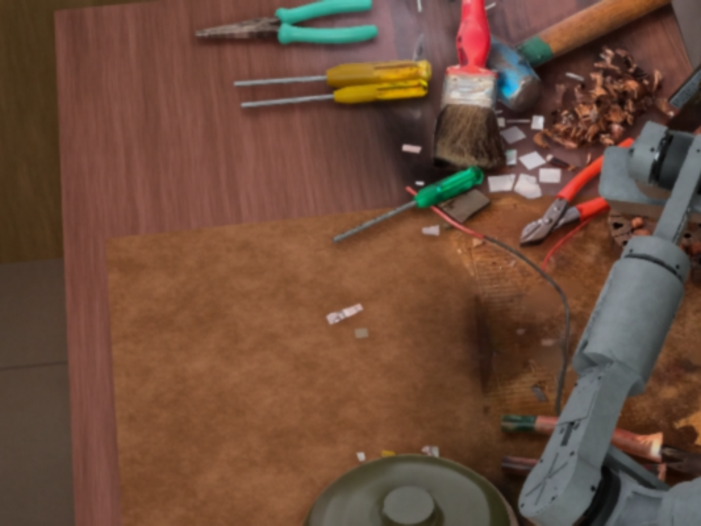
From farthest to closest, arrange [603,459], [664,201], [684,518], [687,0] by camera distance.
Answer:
[687,0] > [664,201] > [603,459] > [684,518]

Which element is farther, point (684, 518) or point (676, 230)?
point (676, 230)

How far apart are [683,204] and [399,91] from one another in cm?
60.7

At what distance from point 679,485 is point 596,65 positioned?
83.9 cm

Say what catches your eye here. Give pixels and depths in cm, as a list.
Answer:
- red handled paint brush (470,117): 238.7 cm
- yellow handled screwdriver (407,71): 246.2 cm
- green handled screwdriver (421,201): 233.6 cm
- red handled wire cutters (538,228): 230.9 cm
- teal handled pliers (268,29): 252.9 cm
- hammer (525,87): 241.8 cm

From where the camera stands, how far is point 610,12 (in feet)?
8.22

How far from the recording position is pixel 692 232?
89.73 inches

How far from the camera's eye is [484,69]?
242.3 centimetres

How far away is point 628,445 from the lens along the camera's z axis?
2106mm

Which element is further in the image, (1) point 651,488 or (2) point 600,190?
(2) point 600,190

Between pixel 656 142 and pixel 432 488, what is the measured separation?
0.34m

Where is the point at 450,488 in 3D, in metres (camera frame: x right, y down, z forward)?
(0.080, 0.180, 2.032)

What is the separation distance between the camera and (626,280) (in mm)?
1852

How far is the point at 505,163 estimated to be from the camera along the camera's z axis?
236.8 cm

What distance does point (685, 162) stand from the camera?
1903 mm

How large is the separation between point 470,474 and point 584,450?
0.27 meters

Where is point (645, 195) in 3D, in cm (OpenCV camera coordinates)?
(23.8, -5.5, 206.0)

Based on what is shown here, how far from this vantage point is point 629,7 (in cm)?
251.5
